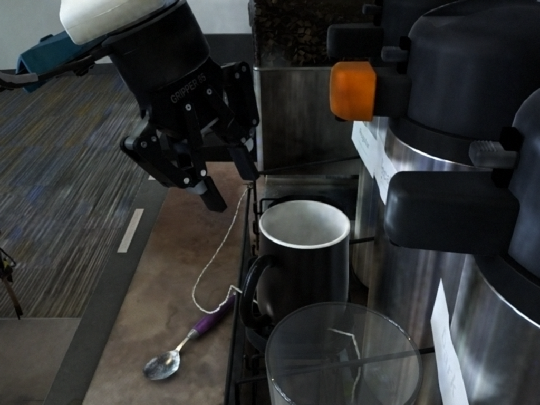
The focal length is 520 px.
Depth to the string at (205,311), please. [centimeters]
64.3 cm
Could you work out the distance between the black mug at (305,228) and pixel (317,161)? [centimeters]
23.5 cm
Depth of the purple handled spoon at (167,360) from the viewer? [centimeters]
59.8 cm
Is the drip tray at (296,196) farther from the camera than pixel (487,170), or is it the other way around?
the drip tray at (296,196)
